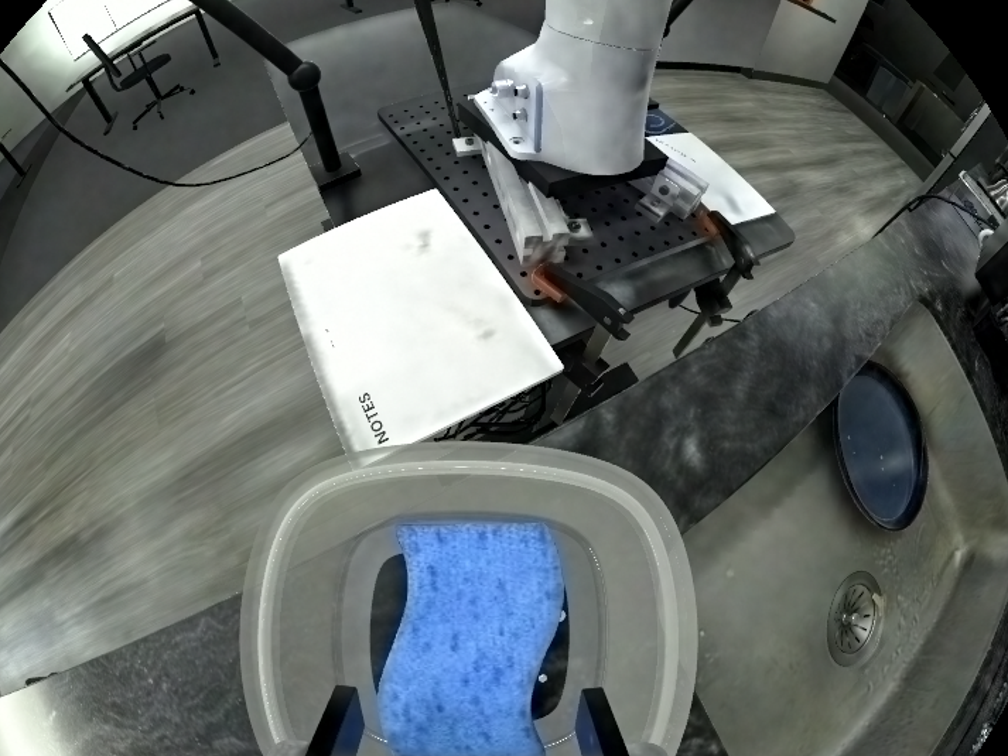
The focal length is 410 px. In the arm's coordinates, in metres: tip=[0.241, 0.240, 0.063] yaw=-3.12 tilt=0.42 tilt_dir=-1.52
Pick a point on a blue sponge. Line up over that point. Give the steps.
Blue sponge: at (495, 616)
Spot straight below the gripper: (471, 672)
Error right in the picture ≈ 0.011 m
Error up in the picture ≈ 0.026 m
Picture right, in the arm's axes = (cos(yaw), sin(yaw)) = (cos(-3.12), sin(-3.12)) = (-1.000, -0.022)
Picture up, in the arm's axes = (-sin(yaw), cos(yaw)) = (0.022, -1.000)
Move = error right × picture right + error up × picture up = 0.011 × (-1.000, -0.022) + 0.026 × (0.022, -1.000) = (-0.010, -0.026) m
Target = tip + move = (0.241, 0.240) + (-0.010, -0.026) = (0.231, 0.214) m
Distance to move = √((-0.010)² + (-0.026)²) = 0.028 m
Lined up before moving (within 0.02 m)? 0.028 ≥ 0.02, so no
